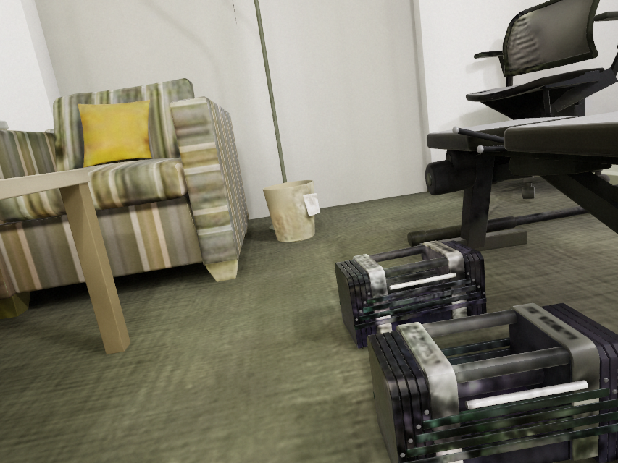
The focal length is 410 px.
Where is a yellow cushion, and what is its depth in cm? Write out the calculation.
Position in the image: (112, 140)
Endpoints: (83, 135), (147, 131)
Size in pixels = √((147 - 83)² + (135 - 131)²) = 64 px
Actual size ≈ 24.3 cm
Depth = focal length × actual size / size in pixels = 410 × 24.3 / 64 = 155.7 cm
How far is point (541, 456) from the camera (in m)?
0.50
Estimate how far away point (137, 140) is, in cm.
159.1
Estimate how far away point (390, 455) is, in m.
0.53
